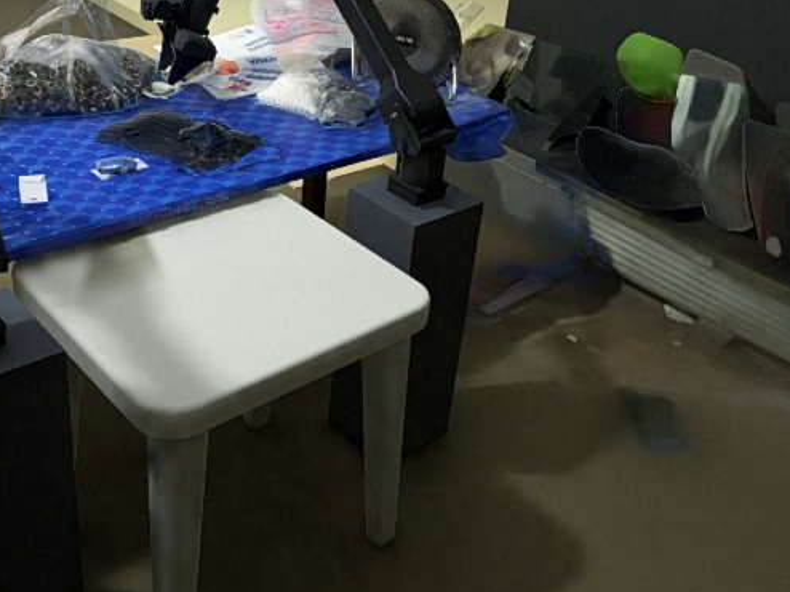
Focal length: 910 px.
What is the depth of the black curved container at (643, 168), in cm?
193.3
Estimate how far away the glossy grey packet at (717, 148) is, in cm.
192.6
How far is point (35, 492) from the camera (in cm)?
94.3
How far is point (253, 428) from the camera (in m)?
1.46
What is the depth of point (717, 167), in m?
1.85
